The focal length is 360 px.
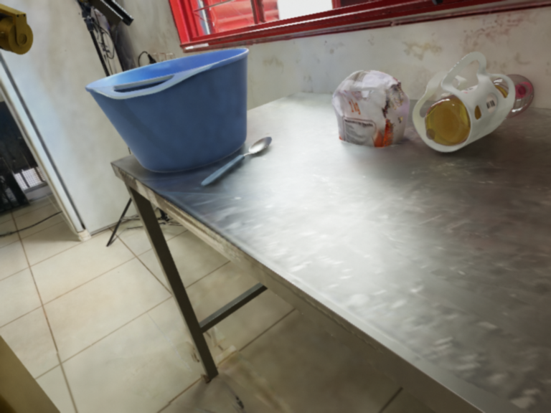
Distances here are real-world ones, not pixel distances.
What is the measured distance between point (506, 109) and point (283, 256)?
419 mm

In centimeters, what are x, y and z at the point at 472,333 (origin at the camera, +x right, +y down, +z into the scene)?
(15.0, 9.7, 27.8)

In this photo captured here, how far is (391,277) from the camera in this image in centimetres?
34.7

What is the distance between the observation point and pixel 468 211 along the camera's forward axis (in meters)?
0.42

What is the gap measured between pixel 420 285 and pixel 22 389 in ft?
1.57

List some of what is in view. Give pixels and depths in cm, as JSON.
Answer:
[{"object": "spoon", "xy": [259, 145], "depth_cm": 73.2}, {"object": "black tripod ring light", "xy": [82, 6], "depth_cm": 154.3}, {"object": "white crumpled paper bag", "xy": [359, 109], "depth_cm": 61.9}, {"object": "blue plastic basin", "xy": [192, 101], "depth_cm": 61.6}]

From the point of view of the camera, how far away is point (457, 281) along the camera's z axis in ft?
1.07

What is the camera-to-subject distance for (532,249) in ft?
1.13

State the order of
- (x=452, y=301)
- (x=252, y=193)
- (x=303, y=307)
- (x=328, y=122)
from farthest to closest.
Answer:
1. (x=328, y=122)
2. (x=252, y=193)
3. (x=303, y=307)
4. (x=452, y=301)

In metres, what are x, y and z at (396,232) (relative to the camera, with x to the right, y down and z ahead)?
(0.135, 0.029, 0.407)

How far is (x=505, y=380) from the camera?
24.3 centimetres

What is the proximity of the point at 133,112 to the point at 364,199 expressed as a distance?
41.4 cm

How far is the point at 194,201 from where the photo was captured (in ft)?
1.89

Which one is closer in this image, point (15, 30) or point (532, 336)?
point (532, 336)

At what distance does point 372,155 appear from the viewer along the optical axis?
60.2 centimetres

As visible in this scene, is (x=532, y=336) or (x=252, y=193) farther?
(x=252, y=193)

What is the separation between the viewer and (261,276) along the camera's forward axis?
0.42m

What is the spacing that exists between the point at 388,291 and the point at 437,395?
9.4 centimetres
